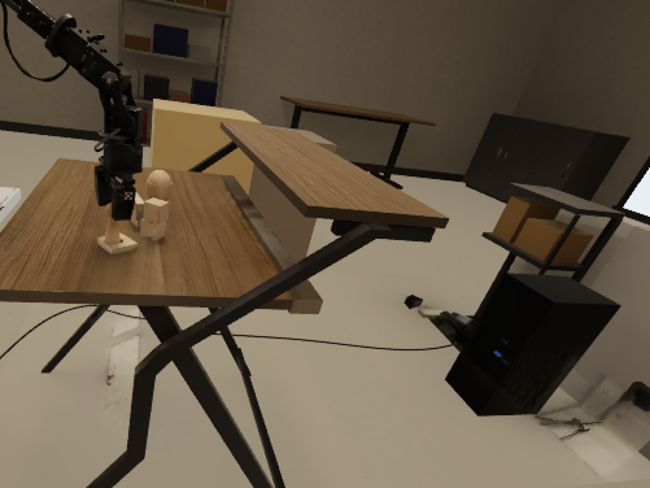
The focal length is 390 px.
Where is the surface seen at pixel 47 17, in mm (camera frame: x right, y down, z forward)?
(-324, -260, 410)

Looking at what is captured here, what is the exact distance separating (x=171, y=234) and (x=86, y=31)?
1.000ft

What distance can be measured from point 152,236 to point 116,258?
3.58 inches

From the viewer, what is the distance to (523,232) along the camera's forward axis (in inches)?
74.50

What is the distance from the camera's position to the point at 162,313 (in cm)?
47.1

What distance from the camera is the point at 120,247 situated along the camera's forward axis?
1.703 ft

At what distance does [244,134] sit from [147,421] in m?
0.635

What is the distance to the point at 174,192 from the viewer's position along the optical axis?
832 mm

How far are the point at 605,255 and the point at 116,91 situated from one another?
6.390 ft

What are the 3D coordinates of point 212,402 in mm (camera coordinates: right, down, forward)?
(-187, 252, 571)

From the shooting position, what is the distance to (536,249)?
183.5 cm

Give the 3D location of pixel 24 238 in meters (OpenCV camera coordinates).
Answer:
(-0.448, -0.012, 0.483)

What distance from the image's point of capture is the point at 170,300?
46.6 centimetres

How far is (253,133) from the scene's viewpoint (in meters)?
0.934

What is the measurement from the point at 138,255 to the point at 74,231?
12.3 cm

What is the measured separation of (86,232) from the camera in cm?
55.1

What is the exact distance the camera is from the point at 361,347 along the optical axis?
5.846 ft
